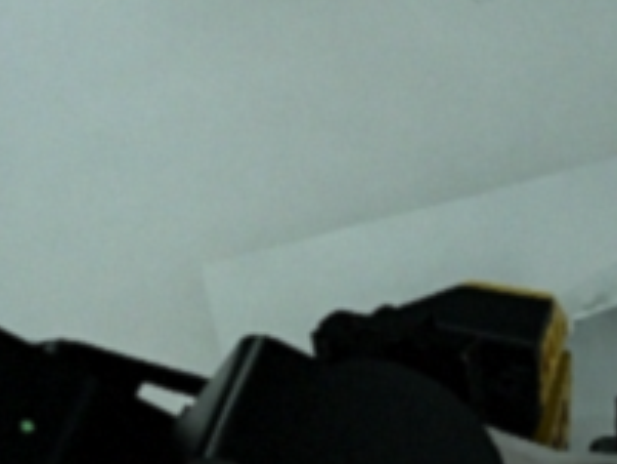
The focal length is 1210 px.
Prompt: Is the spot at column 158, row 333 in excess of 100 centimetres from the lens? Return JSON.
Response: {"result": false}

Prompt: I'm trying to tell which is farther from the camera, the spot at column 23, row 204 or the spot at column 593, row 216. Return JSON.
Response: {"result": "spot at column 23, row 204"}

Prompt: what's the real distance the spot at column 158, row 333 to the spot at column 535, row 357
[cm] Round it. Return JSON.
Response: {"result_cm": 24}

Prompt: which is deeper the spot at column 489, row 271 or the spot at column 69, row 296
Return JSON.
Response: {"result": "spot at column 69, row 296"}

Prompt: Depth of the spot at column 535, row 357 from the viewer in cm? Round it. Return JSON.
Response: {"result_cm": 38}

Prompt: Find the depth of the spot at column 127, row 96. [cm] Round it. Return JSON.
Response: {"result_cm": 74}

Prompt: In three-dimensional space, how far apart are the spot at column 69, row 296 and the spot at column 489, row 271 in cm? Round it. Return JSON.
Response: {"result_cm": 23}

